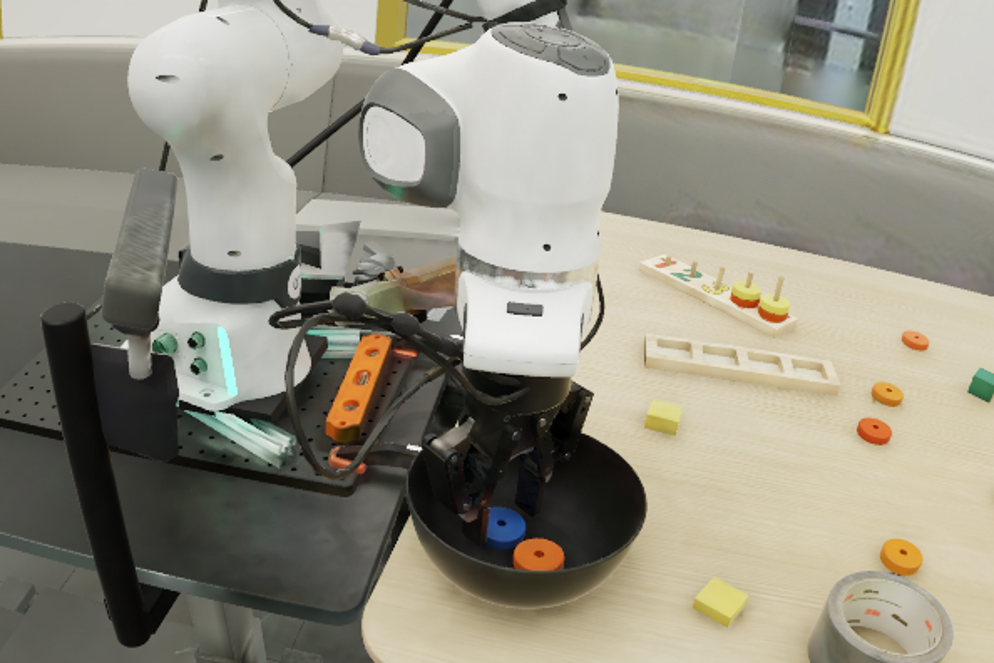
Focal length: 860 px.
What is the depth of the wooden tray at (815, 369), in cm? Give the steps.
Real size: about 21.7 cm
Edges: (644, 350), (838, 378)
Size in pixels = sqrt((838 - 644)^2 + (378 - 350)^2) = 196 px
Distance = focal length * real size / size in pixels = 860 * 21.7 / 196 = 95.2 cm
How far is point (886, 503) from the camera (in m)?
0.749
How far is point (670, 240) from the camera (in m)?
1.228
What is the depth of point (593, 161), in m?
0.465
